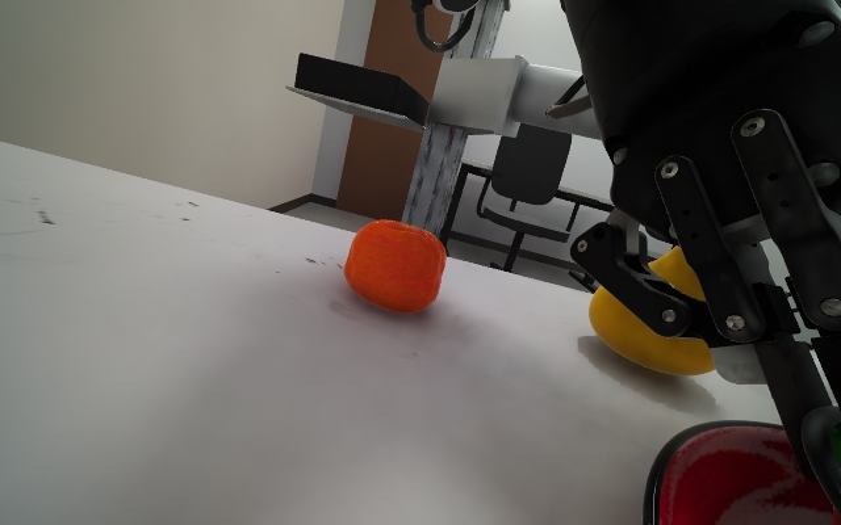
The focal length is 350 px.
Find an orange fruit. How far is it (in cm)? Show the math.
Location: (410, 261)
Endpoints: (348, 254), (441, 278)
Size in the image = √((441 − 348)² + (278 − 254)²) = 96 px
Real size ≈ 5.6 cm
Depth = focal length × real size ÷ size in the image = 350 × 5.6 ÷ 96 = 20.4 cm
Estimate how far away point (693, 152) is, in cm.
12.9
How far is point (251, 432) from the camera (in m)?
0.104
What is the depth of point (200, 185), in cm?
150.5
